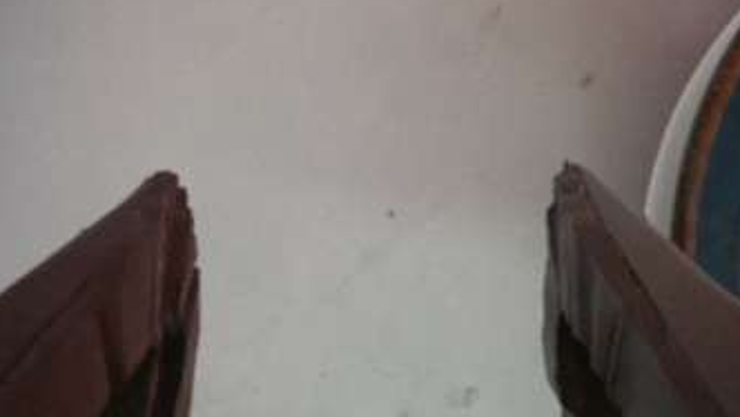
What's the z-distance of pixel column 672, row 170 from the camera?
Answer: 16.7 cm
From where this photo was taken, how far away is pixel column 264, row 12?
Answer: 22.2 cm
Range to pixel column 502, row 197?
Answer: 22.4 cm
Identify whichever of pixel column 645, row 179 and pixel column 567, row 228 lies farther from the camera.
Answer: Pixel column 645, row 179
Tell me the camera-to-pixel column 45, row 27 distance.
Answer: 21.7 cm
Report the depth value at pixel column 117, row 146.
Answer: 21.7 cm
